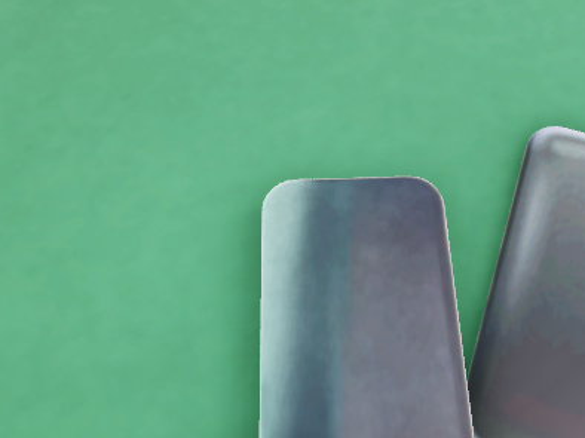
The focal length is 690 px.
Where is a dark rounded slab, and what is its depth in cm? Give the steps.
Location: (400, 368)
Edge pixels: (260, 352), (462, 352)
Size in pixels = 462 − 260 = 202 px
Actual size ≈ 5.4 cm
Distance = focal length × actual size / size in pixels = 690 × 5.4 / 202 = 18.4 cm
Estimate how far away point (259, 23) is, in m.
0.28
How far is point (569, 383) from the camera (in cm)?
20.4
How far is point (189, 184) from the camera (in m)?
0.24
